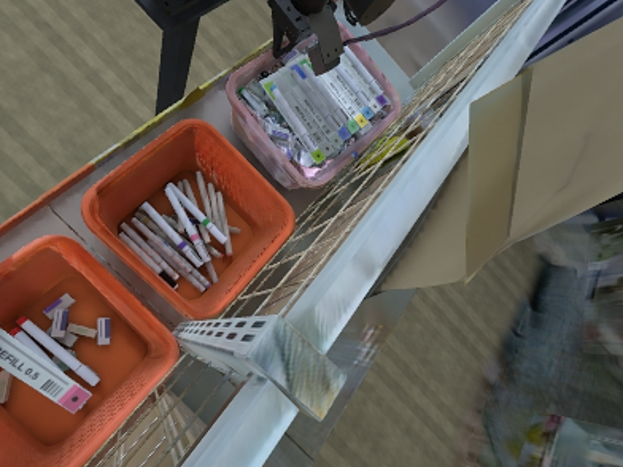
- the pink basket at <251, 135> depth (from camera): 58.4 centimetres
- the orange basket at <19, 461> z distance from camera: 26.6 centimetres
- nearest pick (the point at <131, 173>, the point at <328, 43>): the point at <131, 173>
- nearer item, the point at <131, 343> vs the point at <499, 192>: the point at <499, 192>
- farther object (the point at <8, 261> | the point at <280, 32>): the point at <280, 32>
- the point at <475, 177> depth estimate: 13.7 centimetres
